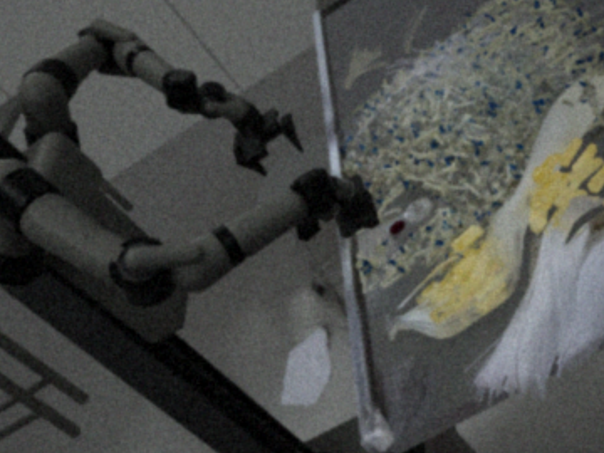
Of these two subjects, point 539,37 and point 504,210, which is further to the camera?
point 539,37

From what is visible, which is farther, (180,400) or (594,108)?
(180,400)

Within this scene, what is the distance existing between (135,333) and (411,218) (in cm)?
61.6

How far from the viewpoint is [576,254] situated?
1.088m

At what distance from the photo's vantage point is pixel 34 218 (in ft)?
3.865

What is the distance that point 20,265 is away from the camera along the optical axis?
1.296m

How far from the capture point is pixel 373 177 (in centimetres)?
156.1

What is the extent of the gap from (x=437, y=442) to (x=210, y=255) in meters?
0.437

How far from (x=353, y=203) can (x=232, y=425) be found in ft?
2.271

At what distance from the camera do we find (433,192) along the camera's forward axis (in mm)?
1399

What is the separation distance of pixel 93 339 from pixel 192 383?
9.17 inches

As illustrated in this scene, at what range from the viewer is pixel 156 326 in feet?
5.019

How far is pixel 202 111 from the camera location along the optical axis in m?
1.533

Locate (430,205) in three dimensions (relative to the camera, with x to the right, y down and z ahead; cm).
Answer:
(22.4, -3.7, 136.5)

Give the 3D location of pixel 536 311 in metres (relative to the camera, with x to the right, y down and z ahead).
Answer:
(0.327, 0.118, 1.081)

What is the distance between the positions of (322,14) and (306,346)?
1128 millimetres

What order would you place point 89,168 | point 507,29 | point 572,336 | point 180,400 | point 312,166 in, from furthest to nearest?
point 312,166, point 180,400, point 507,29, point 89,168, point 572,336

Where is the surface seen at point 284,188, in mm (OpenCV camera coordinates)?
(-54, -118, 2479)

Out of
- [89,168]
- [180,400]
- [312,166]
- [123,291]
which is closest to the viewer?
[123,291]

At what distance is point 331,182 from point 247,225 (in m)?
0.149

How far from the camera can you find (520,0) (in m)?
1.650

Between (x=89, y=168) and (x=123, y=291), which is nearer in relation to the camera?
(x=123, y=291)

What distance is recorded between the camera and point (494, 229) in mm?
1217
